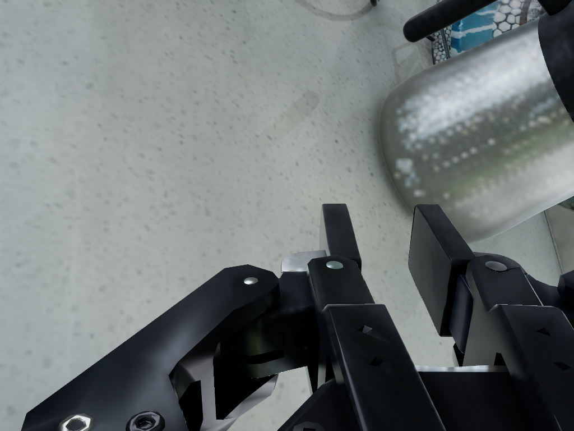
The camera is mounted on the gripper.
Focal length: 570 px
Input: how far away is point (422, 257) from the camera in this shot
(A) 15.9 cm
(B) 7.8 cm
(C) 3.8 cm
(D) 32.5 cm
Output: A
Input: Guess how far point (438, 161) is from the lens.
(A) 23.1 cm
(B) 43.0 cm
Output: B
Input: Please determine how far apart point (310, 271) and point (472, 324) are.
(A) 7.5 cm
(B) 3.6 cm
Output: B
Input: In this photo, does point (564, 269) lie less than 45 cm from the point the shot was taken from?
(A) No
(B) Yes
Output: A
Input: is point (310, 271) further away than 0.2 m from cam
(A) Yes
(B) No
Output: B
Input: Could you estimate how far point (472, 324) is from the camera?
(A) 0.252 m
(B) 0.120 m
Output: B
